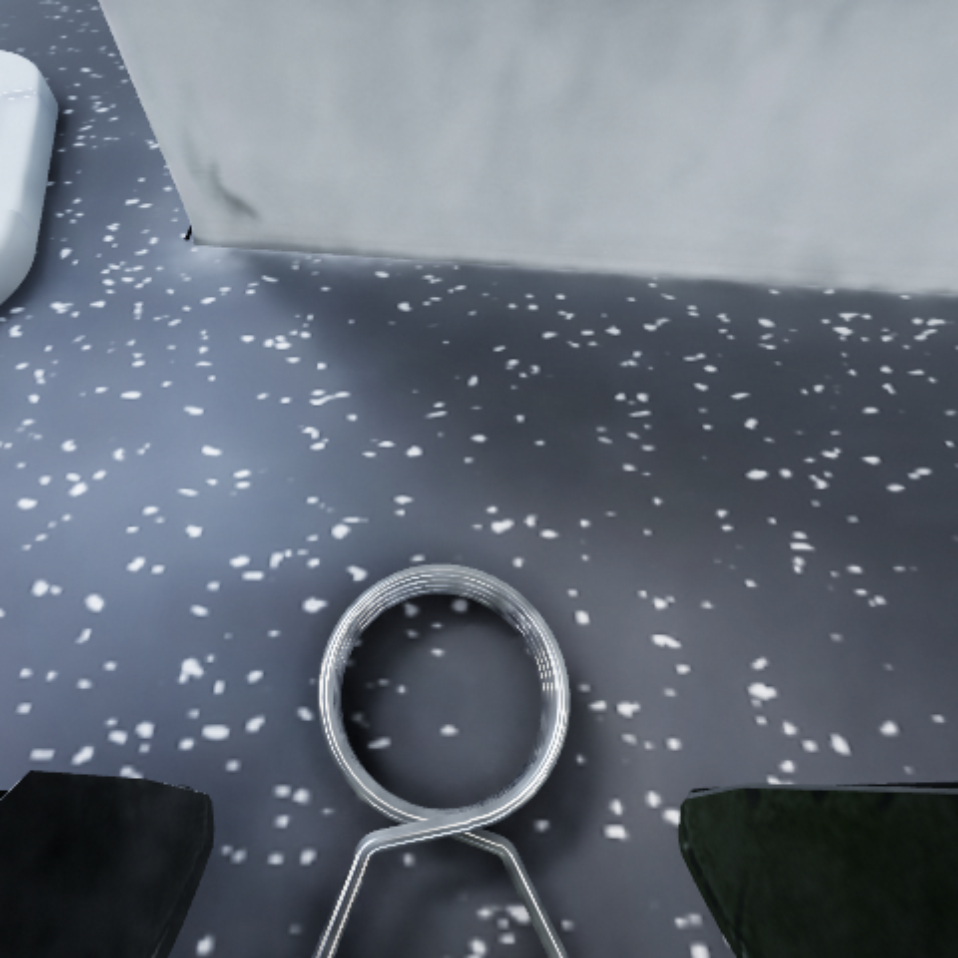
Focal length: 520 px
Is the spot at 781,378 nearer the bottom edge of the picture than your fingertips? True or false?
false

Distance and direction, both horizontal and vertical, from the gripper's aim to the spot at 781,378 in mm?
124 mm to the right, 74 mm up

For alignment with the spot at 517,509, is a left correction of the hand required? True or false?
false

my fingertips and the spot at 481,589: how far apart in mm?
50 mm

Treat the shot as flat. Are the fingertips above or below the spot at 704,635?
below

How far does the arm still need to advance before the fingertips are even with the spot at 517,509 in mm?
72 mm

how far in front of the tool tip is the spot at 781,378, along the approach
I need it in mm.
103 mm

